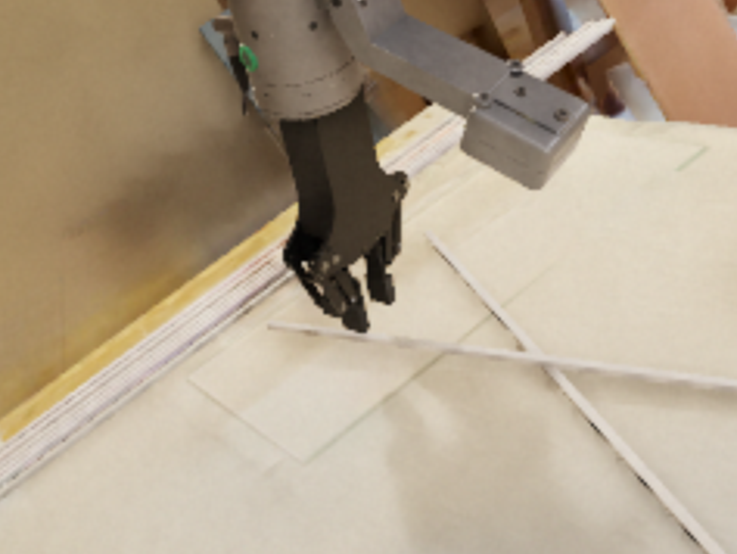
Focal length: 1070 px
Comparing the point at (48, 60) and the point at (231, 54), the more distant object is the point at (48, 60).
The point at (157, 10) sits 1.49 m from the camera.
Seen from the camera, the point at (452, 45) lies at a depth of 0.49 m.
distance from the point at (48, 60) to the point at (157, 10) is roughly 0.17 m
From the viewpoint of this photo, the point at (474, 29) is 1.73 m away.
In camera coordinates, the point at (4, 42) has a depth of 1.40 m.
